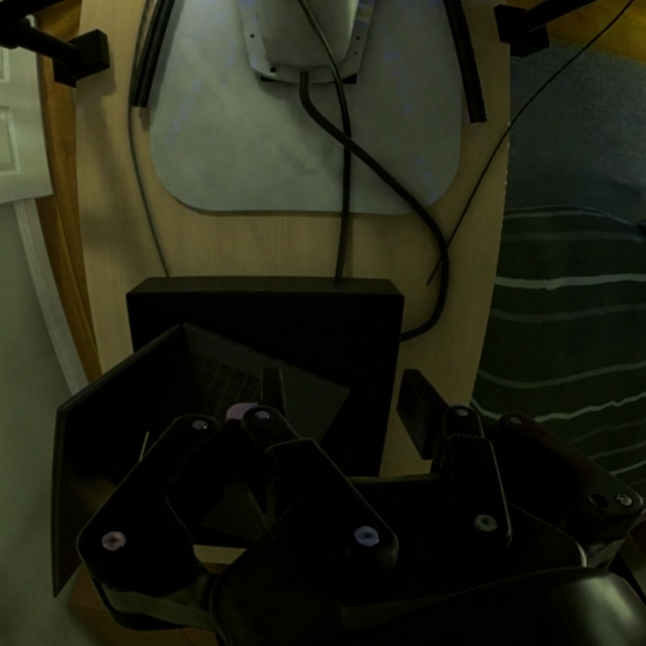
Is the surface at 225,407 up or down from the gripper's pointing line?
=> Move the gripper down.
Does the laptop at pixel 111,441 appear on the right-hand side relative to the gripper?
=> No
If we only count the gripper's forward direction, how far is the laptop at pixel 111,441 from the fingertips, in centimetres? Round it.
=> 20cm or so.
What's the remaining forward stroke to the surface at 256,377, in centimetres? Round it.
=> Around 31cm forward.
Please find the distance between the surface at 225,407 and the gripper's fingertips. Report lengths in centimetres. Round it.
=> About 38cm.
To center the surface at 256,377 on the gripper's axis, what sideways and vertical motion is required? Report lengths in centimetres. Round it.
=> Go 5cm to the left and 13cm down.
